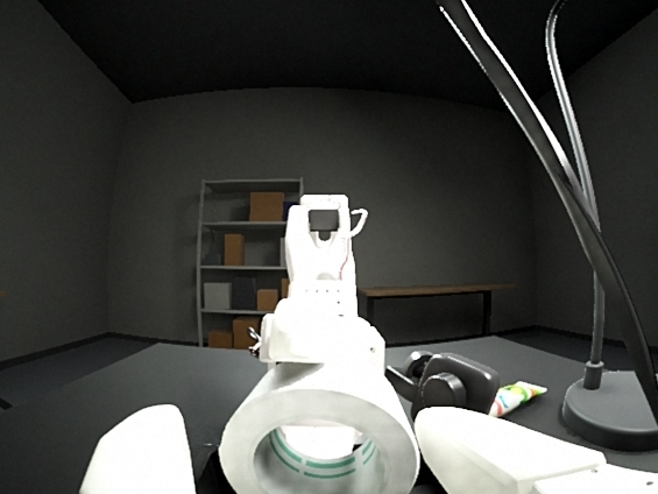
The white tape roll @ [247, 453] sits 4.7 cm from the camera.
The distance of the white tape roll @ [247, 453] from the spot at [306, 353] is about 2.6 cm.
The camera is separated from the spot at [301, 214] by 28.7 cm.
